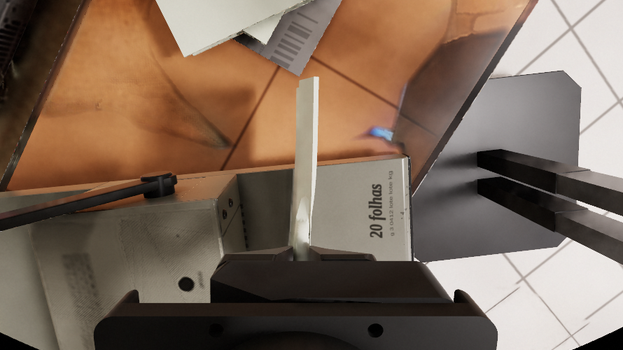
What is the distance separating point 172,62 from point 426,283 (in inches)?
14.02

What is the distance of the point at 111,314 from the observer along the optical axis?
8.5 centimetres

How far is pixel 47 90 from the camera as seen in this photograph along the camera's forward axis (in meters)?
0.36

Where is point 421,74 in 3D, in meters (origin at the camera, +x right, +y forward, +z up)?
(0.122, 0.377, 0.112)

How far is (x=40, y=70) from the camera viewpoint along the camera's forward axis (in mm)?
513

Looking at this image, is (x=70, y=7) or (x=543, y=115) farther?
(x=543, y=115)

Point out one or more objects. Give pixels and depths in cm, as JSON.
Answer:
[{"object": "thin calendar slab", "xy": [305, 103], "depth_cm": 19.6}]

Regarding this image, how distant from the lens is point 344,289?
100mm

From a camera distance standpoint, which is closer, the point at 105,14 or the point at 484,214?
the point at 105,14

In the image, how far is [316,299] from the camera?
9.1 cm

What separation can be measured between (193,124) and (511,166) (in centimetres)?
89.7

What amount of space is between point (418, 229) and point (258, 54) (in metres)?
0.97

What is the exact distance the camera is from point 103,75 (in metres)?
0.36

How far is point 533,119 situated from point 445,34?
3.091 feet

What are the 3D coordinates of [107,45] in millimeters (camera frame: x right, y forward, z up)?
(-218, 356, 139)

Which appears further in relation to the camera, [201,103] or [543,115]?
[543,115]

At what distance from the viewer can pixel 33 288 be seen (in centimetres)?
34.4

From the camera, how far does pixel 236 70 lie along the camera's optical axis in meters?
0.37
